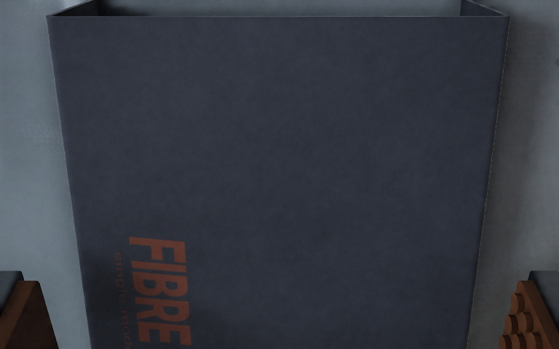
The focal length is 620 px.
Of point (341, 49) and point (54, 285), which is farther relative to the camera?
point (54, 285)

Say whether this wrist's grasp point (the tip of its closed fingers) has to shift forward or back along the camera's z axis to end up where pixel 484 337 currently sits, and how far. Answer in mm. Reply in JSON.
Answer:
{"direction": "forward", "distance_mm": 33}

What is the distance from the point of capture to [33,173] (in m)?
0.13

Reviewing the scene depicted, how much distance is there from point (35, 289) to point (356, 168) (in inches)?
2.13

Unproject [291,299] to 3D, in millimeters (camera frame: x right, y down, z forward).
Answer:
(2, 23, 112)

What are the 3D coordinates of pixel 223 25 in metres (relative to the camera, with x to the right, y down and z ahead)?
(-0.008, -0.023, 0.094)

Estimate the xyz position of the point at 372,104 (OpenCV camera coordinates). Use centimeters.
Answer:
(1.5, -1.1, 9.9)

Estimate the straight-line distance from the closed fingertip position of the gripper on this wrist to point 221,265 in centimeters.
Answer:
1.1

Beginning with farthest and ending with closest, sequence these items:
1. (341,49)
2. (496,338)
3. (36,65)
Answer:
(496,338) > (36,65) > (341,49)

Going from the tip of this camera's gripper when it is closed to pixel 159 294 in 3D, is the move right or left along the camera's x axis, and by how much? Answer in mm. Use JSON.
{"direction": "left", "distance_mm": 21}

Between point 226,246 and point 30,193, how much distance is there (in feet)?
0.17

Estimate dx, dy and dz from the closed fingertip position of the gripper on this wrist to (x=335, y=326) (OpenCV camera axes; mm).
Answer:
(11, 10, 0)

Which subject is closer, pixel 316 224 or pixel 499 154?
pixel 316 224

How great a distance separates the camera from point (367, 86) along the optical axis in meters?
0.10

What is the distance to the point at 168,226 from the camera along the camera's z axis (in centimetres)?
10.7

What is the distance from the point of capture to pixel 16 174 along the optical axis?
0.434 feet

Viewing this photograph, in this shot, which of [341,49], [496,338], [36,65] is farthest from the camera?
[496,338]

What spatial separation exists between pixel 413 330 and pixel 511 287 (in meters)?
0.04

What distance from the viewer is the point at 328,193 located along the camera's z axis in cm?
10.4

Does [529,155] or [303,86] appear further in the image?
[529,155]

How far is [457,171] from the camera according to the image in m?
0.10

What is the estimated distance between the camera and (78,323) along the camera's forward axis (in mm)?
146

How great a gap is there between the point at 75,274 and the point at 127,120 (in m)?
0.06

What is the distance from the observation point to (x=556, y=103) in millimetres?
126

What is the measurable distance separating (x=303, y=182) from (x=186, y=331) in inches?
1.43

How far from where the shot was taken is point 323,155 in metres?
0.10
